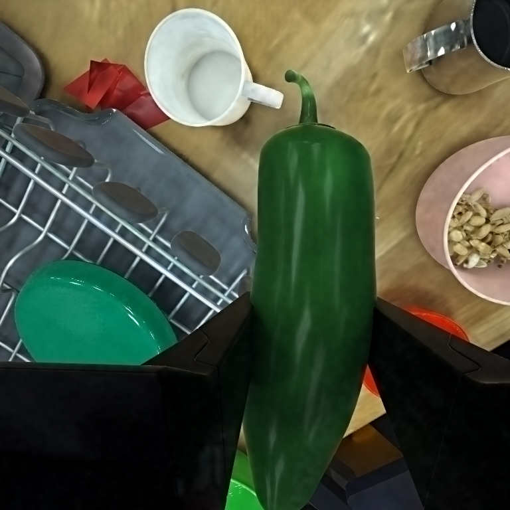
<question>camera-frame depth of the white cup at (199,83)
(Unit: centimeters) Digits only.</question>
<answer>29.2</answer>
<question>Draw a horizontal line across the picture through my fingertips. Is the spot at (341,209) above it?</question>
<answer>yes</answer>
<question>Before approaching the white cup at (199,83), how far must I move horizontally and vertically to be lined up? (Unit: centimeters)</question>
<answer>left 8.3 / up 10.5</answer>
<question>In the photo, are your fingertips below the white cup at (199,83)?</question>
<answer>yes</answer>
